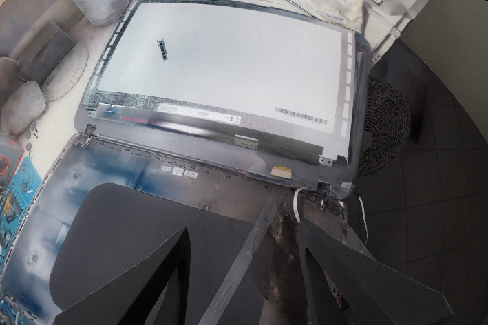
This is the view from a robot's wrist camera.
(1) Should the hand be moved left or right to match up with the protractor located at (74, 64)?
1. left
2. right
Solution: 1
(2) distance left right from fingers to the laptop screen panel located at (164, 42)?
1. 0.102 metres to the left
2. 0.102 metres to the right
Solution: 1
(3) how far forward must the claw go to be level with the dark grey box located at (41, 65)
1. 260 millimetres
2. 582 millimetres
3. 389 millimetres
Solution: 1
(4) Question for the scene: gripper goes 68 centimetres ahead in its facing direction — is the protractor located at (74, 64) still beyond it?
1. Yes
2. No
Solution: 2
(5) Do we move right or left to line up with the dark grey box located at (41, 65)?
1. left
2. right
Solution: 1
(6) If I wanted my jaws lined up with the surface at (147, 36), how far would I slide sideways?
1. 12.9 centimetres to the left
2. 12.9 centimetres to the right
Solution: 1
